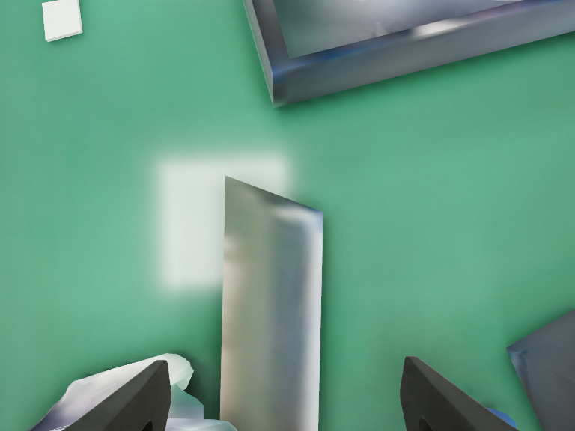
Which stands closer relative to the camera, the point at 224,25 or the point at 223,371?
the point at 223,371

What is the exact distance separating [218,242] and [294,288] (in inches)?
1.53

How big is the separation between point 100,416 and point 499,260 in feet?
0.517

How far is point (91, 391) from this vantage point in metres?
0.148

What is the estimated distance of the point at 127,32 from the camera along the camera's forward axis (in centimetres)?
16.7

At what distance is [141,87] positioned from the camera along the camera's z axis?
0.166 m

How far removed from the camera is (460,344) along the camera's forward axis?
0.164m

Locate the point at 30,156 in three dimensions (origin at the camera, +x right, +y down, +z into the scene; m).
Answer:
(-0.108, -0.025, 0.163)

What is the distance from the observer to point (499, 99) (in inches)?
6.67

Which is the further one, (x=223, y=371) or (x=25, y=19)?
(x=25, y=19)

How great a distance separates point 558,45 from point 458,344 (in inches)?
5.46

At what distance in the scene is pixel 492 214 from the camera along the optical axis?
0.167 metres

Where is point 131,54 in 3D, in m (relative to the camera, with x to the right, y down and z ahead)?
(-0.067, -0.069, 0.166)

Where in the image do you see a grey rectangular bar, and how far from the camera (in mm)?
[257, 350], 146 mm

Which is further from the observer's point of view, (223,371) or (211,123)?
(211,123)

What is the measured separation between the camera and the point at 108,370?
6.01 inches

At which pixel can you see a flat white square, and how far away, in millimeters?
(57, 18), 164 millimeters

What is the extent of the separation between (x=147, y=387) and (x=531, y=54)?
7.71 inches

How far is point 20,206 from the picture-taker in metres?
0.162
